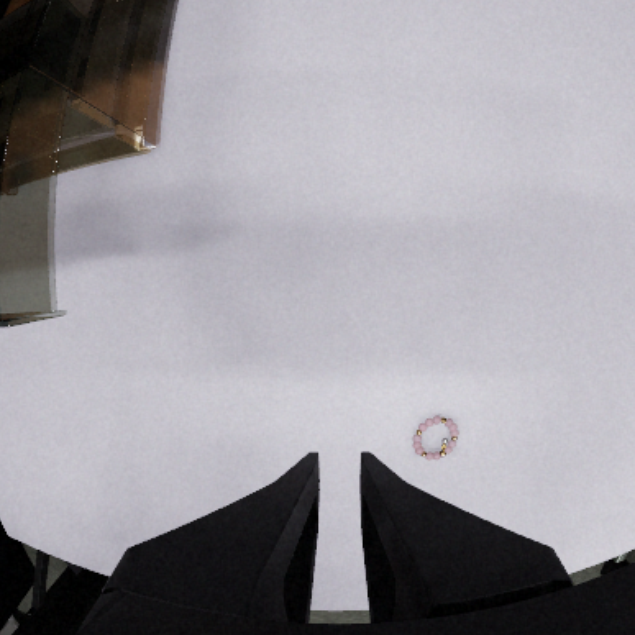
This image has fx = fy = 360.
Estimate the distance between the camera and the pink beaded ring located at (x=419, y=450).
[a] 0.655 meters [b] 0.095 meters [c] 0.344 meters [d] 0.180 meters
[d]
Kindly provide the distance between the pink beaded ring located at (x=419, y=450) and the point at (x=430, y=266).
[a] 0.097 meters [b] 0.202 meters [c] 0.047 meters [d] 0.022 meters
[a]
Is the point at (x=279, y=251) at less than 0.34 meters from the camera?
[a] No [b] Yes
[b]
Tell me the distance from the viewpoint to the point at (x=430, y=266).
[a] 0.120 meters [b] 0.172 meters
[b]
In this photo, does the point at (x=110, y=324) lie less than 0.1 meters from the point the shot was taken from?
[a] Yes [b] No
[b]
